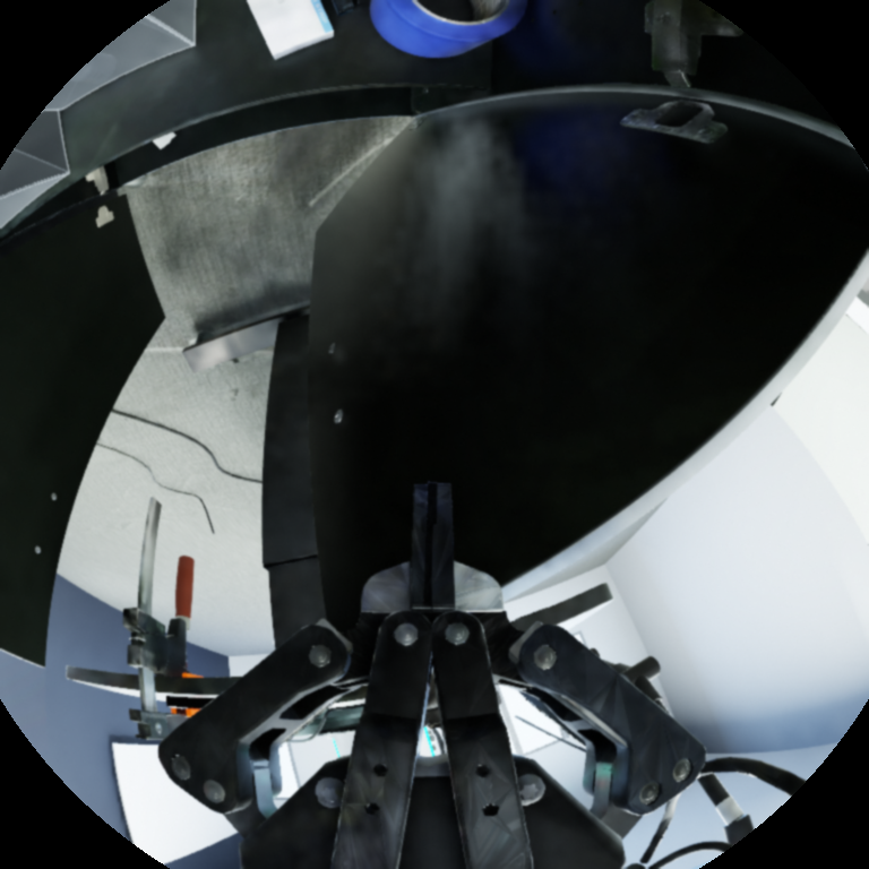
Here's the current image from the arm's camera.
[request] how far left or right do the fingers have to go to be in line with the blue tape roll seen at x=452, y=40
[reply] right by 0.5 inches
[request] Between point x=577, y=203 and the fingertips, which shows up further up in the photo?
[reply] point x=577, y=203
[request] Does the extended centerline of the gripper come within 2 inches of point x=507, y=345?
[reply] yes
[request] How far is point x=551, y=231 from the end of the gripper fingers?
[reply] 4.6 inches
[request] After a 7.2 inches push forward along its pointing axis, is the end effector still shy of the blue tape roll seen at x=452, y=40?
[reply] yes
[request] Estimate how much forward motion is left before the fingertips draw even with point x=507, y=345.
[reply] 1.9 inches
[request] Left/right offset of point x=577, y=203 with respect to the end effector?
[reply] right by 2.4 inches
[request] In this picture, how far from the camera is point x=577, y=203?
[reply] 4.6 inches
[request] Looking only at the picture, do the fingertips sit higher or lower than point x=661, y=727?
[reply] higher
